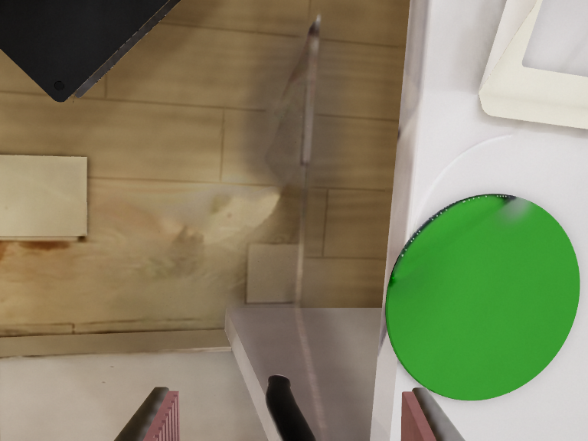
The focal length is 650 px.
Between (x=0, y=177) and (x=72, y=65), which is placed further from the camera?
(x=0, y=177)

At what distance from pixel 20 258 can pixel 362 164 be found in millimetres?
694

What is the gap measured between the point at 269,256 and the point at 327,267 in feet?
0.421

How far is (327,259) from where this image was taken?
136.5 centimetres

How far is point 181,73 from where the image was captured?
123.4 centimetres

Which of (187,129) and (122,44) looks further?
(187,129)

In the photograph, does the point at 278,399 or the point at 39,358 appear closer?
the point at 278,399

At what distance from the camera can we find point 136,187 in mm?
1250

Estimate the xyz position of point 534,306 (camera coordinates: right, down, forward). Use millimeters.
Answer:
(179, 64, 486)

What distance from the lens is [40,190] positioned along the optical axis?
1.202m

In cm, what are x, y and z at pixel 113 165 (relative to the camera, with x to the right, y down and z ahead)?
(-34.2, -10.4, 123.3)

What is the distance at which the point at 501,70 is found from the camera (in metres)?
0.445

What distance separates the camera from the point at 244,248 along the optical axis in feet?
4.329

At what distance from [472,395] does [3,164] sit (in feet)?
3.231

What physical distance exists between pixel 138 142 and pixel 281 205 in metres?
0.306

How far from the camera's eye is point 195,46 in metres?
1.231

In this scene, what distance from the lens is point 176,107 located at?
48.89 inches
